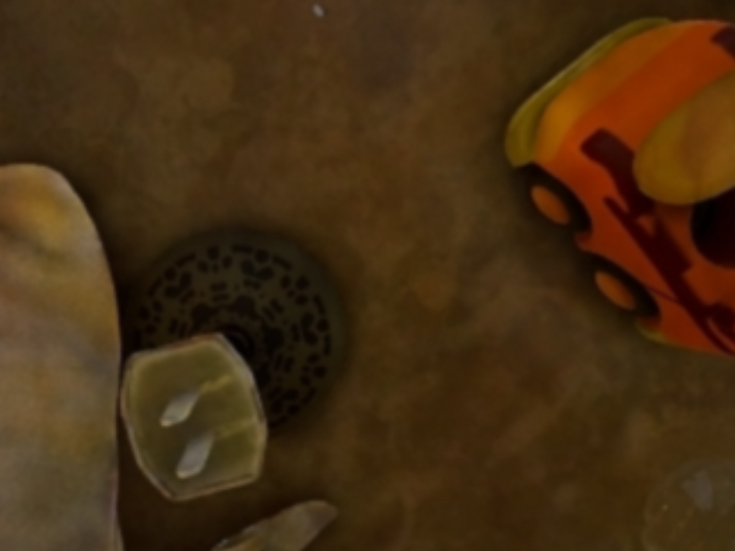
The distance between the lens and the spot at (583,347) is 23.9 centimeters.
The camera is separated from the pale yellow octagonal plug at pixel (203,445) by 12.2 centimeters.
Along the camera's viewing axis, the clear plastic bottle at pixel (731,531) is 20.7 centimeters out.
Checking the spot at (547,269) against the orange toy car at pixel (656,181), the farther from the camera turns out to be the spot at (547,269).
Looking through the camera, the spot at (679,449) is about 25.1 centimeters away.
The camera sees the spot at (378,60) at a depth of 21.1 centimeters.
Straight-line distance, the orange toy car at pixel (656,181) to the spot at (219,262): 15.3 centimeters.
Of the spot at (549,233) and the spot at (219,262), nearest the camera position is the spot at (219,262).
